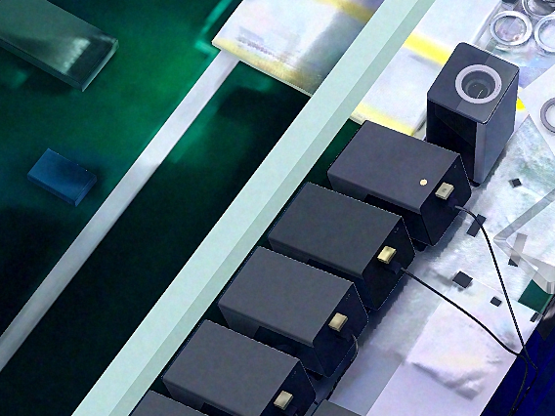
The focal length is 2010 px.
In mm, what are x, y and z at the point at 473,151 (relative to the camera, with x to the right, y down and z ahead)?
(370, -106, 3798)

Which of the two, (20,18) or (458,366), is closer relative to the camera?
(458,366)

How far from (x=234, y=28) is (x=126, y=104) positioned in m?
0.27

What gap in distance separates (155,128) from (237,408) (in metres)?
0.73

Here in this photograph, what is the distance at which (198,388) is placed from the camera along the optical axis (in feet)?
11.75

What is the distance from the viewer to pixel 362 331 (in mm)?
3790

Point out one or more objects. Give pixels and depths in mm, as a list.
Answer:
- black housing (480, 120): 3695 mm

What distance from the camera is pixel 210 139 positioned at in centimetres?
401.2

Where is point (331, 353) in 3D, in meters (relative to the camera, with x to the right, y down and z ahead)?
(0.099, 0.264, 3.646)

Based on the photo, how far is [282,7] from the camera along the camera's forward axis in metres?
4.13

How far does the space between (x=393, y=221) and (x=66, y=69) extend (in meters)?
0.80

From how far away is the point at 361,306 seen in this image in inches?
144.94

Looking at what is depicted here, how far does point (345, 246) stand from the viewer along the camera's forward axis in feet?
12.09

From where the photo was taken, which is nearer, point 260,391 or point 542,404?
point 260,391

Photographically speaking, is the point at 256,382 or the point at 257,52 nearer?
the point at 256,382

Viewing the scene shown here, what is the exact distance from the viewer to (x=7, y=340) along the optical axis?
380.5cm

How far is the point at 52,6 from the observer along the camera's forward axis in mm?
4135

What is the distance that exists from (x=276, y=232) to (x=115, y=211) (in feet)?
1.20
